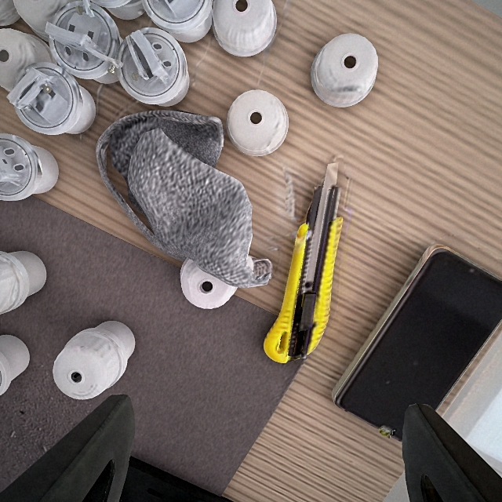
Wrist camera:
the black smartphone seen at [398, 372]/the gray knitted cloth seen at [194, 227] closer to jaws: the gray knitted cloth
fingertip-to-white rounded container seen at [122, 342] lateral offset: 11.8 centimetres left
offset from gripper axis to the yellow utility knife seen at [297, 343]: 2.7 centimetres right and 13.6 centimetres down
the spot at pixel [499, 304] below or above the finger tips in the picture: above
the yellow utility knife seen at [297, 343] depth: 31.5 centimetres
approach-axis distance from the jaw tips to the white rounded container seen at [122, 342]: 16.4 centimetres
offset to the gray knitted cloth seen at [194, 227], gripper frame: 5.6 centimetres left, 3.8 centimetres down and 18.7 centimetres forward
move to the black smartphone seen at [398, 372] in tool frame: 11.1 centimetres right, 15.7 centimetres down and 16.5 centimetres forward
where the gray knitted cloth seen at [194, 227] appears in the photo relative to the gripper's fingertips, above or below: above
